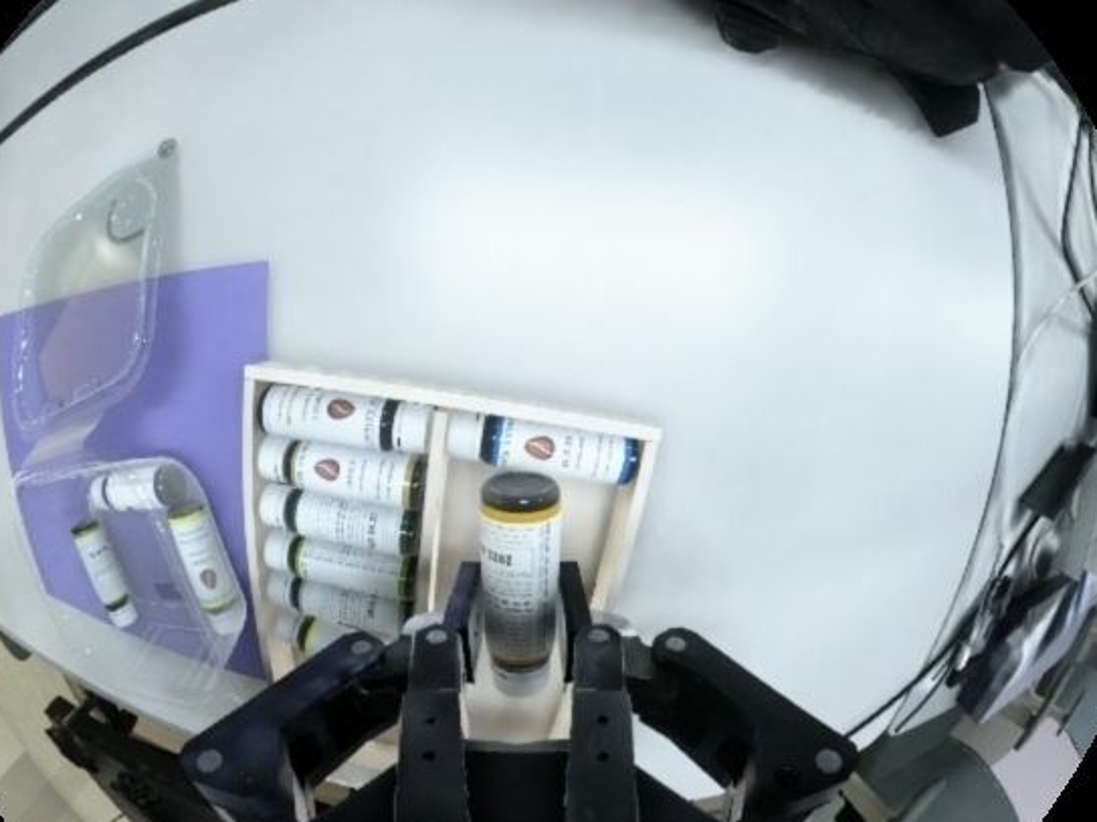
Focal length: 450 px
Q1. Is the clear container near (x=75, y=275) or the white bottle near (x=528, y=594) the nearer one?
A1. white bottle

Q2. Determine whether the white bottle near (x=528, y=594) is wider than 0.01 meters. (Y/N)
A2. Y

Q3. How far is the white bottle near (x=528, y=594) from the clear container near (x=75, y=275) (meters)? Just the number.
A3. 0.309

